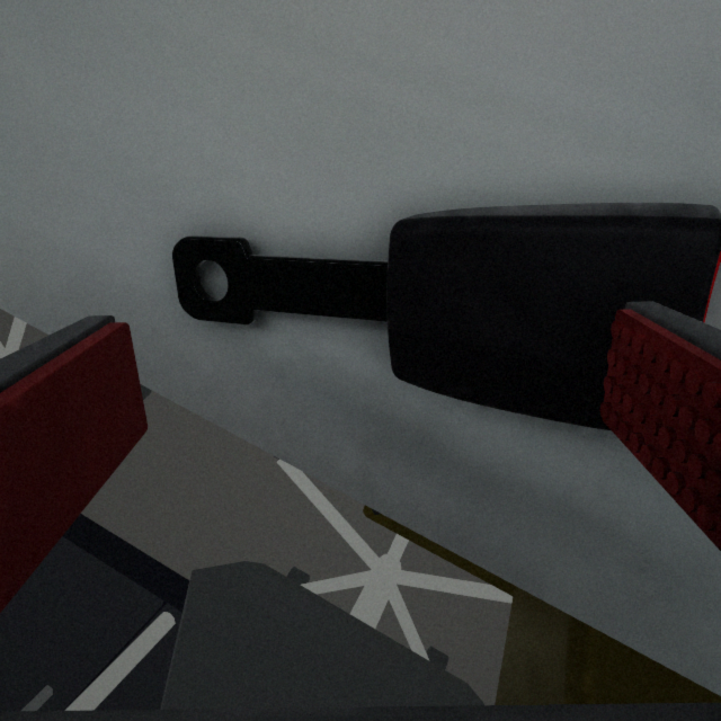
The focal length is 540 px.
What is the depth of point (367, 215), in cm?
16.2
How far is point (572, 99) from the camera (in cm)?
13.3
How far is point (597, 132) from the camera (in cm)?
13.4
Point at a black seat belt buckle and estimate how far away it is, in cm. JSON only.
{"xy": [514, 308], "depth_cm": 12.4}
